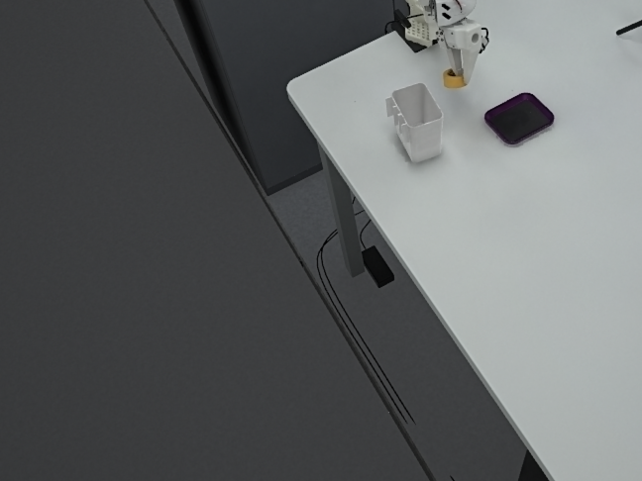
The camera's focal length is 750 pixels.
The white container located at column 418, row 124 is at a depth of 1.35 m.
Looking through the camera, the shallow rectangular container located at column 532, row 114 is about 1.32 m away.
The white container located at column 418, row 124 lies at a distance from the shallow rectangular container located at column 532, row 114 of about 0.21 m.
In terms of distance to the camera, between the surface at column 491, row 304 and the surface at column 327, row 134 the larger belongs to the surface at column 327, row 134.
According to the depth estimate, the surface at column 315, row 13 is 1.72 m from the camera.
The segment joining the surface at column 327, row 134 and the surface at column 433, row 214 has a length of 0.26 m.
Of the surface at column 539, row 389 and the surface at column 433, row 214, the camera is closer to the surface at column 539, row 389.
